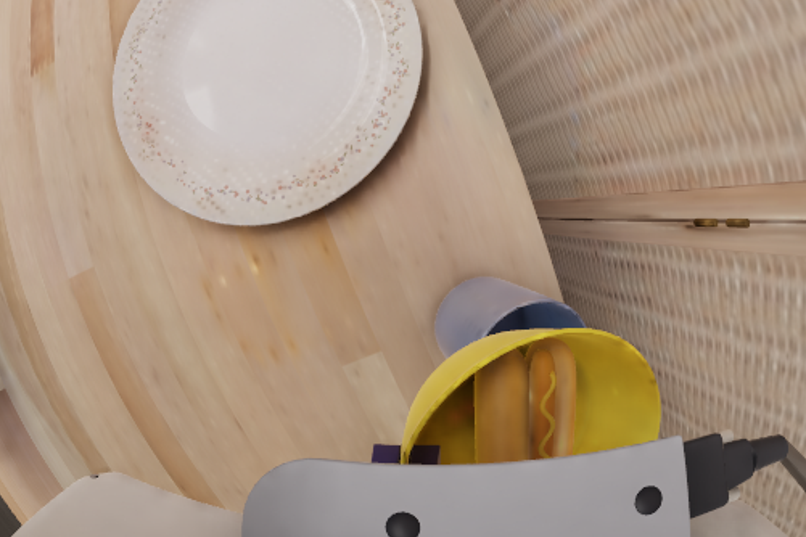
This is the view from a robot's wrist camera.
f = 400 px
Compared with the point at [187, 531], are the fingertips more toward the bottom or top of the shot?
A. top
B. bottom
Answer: A
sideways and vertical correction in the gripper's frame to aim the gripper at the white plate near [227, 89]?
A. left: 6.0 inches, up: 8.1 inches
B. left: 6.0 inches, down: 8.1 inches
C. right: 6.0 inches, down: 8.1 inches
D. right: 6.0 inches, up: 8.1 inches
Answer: A
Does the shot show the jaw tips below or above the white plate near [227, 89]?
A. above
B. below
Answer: B
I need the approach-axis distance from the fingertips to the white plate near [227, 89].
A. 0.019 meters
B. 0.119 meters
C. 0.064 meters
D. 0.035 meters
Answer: B
